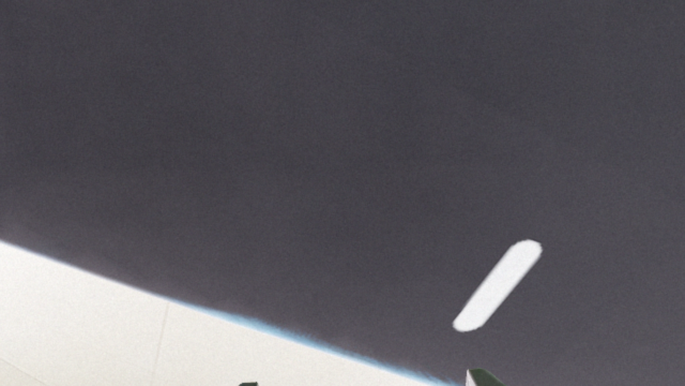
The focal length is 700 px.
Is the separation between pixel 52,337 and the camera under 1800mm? Yes.
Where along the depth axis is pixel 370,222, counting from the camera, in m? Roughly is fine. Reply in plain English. Seen from the camera, pixel 370,222 lies at a depth of 0.19m.
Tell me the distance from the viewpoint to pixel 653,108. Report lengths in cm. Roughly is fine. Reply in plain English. Pixel 653,108 appears at a camera distance of 17cm.
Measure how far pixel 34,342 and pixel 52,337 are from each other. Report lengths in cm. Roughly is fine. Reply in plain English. The distance separating pixel 34,342 and pixel 52,337 is roughly 4cm.
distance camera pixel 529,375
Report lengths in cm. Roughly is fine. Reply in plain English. Pixel 529,375 sits 23cm from the camera.
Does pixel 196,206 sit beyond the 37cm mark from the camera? No.
